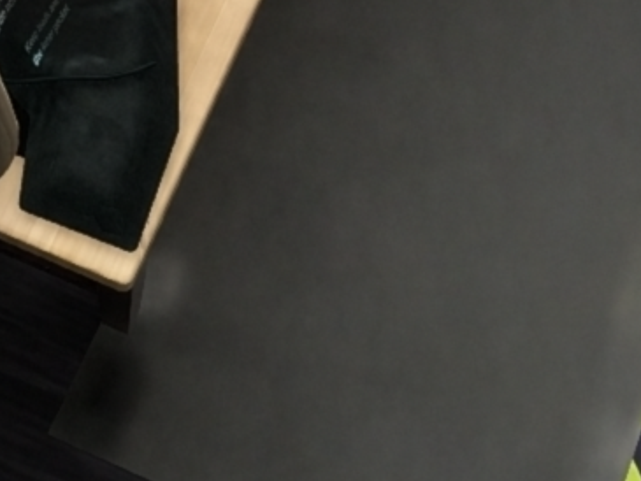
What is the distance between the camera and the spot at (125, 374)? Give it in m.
Roughly 1.63 meters from the viewpoint.

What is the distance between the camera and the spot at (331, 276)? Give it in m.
Roughly 1.73 meters from the viewpoint.

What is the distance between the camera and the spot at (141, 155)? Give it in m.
Roughly 0.67 meters from the viewpoint.

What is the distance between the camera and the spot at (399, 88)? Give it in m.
Roughly 1.82 meters from the viewpoint.

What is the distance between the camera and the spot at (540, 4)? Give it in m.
Roughly 1.91 meters from the viewpoint.

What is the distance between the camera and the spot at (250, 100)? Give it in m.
Roughly 1.75 meters from the viewpoint.

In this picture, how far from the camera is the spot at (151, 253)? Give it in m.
Roughly 1.67 meters from the viewpoint.

